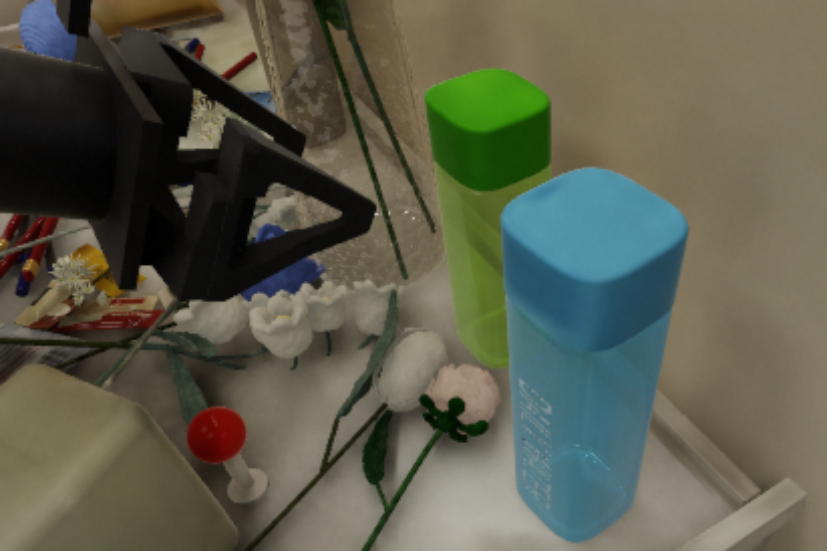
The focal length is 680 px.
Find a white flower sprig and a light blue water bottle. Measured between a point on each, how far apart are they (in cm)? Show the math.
White flower sprig: at (67, 270), depth ≈ 51.4 cm
Light blue water bottle: at (560, 443), depth ≈ 31.5 cm
Offset across the image ≈ 37.0 cm
Depth offset = 51.4 − 31.5 = 19.9 cm
Straight-line distance = √(offset across the image² + depth offset²) = √(37.0² + 19.9²) = 42.0 cm
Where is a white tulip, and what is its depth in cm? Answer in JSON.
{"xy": [389, 366], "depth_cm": 43.1}
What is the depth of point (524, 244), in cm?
24.9
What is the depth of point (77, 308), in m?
0.522
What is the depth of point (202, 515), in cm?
34.3
